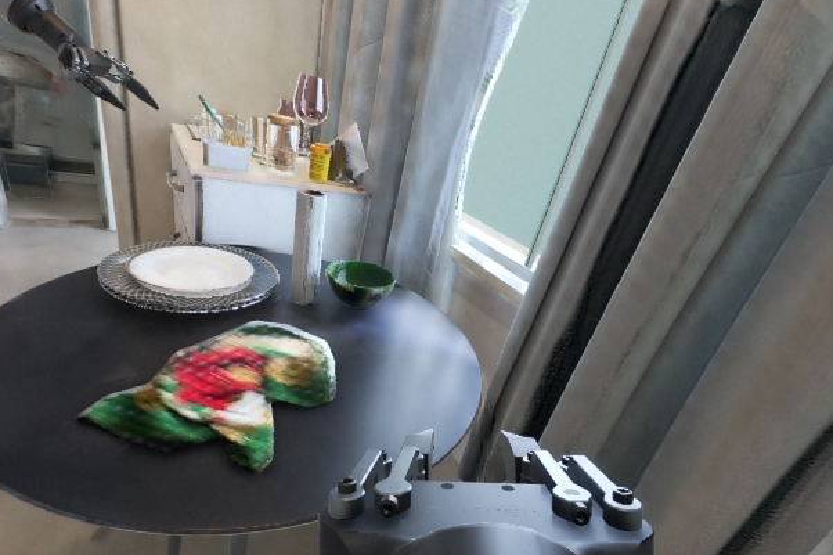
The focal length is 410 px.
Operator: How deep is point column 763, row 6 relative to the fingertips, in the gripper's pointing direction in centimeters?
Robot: 13.1
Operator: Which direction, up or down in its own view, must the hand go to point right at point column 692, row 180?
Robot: up
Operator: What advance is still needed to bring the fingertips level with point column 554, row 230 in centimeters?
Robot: 33.2
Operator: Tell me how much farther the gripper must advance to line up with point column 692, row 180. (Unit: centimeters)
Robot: 17.1
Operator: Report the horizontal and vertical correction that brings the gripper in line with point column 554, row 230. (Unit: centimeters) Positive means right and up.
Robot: (13.1, 18.0)
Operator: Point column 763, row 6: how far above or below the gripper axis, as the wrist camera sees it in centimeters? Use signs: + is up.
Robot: 32.6
